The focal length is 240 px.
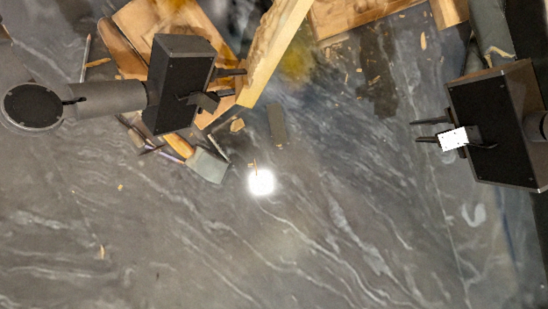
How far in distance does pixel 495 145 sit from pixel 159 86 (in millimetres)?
462

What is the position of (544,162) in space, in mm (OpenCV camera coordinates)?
(325, 10, 323)

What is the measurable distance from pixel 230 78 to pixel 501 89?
17.93 inches

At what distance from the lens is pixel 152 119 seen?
1.189 feet

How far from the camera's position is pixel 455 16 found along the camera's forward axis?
61.4cm

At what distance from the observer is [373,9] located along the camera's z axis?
0.583 m

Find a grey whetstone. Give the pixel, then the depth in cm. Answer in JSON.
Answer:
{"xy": [213, 164], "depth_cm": 58.6}

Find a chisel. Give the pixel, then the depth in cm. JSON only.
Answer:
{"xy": [178, 141], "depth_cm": 54.8}

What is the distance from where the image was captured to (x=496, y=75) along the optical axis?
1.013ft

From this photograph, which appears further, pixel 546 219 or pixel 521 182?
pixel 546 219

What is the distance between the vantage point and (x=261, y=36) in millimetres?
404

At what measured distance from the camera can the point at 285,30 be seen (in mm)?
362

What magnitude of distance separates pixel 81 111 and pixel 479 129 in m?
0.514

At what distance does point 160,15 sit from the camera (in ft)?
1.630

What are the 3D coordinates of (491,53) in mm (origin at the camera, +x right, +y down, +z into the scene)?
(503, -237, 607)

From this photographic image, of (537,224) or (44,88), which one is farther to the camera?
(537,224)

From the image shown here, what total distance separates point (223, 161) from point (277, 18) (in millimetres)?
345

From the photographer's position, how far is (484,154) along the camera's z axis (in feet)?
1.203

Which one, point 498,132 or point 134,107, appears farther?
point 498,132

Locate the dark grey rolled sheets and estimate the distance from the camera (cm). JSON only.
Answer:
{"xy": [487, 39], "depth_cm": 59.6}
